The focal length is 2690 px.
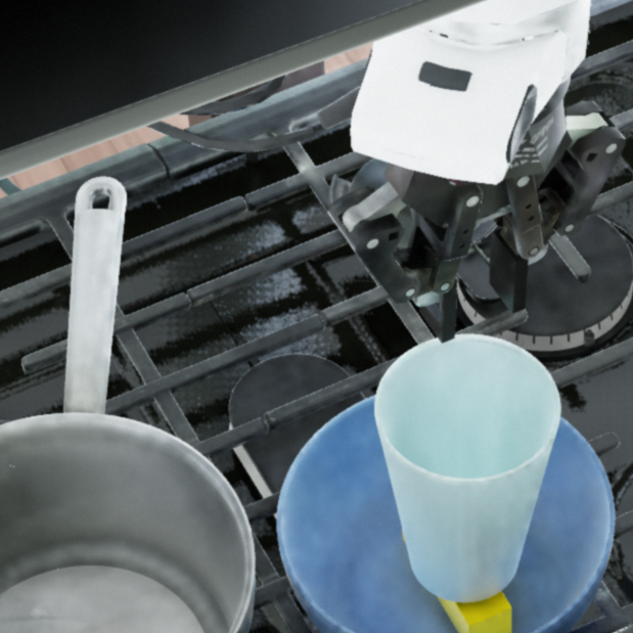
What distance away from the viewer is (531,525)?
55.75 inches

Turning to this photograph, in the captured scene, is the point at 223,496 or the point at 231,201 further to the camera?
the point at 231,201

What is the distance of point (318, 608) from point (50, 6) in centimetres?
79.8

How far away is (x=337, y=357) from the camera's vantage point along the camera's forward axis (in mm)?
1581

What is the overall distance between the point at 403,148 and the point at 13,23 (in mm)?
515

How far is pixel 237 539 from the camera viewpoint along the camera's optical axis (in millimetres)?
1347

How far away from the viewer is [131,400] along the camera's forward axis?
149.5cm

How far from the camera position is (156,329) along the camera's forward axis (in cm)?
160.0

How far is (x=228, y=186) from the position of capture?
1.64 metres

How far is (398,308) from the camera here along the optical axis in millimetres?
1527

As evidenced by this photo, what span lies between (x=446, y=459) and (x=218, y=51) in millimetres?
795

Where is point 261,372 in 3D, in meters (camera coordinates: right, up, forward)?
(-0.032, -0.032, 1.546)

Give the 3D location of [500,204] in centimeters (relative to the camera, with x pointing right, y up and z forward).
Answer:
(8.2, 5.0, 119.4)

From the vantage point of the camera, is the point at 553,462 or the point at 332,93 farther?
the point at 332,93

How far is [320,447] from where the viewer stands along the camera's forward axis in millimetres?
1393

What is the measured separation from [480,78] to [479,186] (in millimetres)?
121

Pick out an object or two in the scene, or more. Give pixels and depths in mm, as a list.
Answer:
- light teal cup (434, 422): 1341 mm
